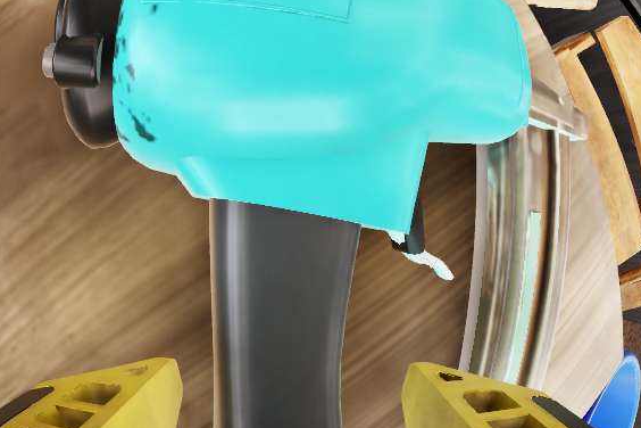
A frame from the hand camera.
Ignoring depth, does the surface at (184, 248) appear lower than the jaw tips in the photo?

no

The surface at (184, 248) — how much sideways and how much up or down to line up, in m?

0.039m to the left and 0.019m up

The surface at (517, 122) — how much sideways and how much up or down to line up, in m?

0.073m to the right and 0.069m up

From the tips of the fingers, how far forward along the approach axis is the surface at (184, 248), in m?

0.041m

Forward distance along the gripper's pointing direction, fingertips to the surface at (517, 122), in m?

0.040m

